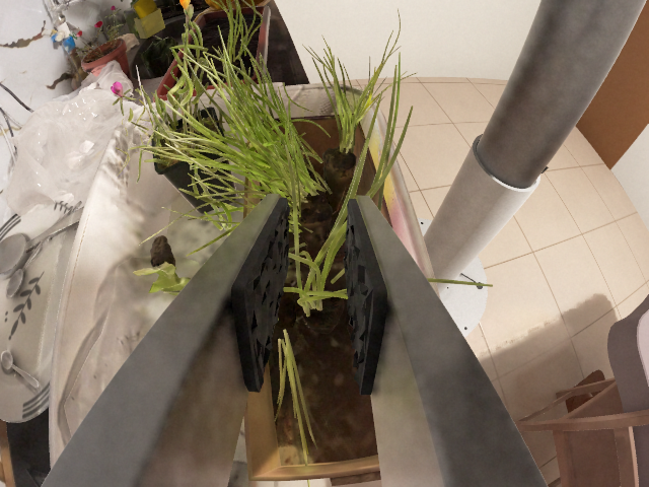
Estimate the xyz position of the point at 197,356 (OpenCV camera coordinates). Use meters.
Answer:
(-0.013, 0.012, 0.029)

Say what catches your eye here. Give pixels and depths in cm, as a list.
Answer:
- wooden chair (600,433): 59.5 cm
- green chive seedling (322,314): 20.6 cm
- steel spoon (11,288): 23.5 cm

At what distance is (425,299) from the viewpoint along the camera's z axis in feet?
0.128

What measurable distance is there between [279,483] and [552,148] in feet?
1.884

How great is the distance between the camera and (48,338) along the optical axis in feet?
0.719

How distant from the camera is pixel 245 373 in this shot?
0.154ft

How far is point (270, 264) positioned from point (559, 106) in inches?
19.33

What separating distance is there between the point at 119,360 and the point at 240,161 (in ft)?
0.618

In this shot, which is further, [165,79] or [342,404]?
[165,79]

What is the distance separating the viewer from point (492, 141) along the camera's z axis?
1.569 ft

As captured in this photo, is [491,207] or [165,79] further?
[491,207]

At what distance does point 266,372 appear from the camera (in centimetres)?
20.6

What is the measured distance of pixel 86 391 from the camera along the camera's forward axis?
6.39 inches

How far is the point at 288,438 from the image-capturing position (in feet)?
0.650

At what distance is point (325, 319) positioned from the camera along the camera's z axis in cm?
20.4

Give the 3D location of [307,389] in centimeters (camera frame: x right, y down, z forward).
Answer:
(-1.3, 10.9, 21.6)

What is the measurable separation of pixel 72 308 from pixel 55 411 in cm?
7.7

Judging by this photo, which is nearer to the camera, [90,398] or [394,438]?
[394,438]
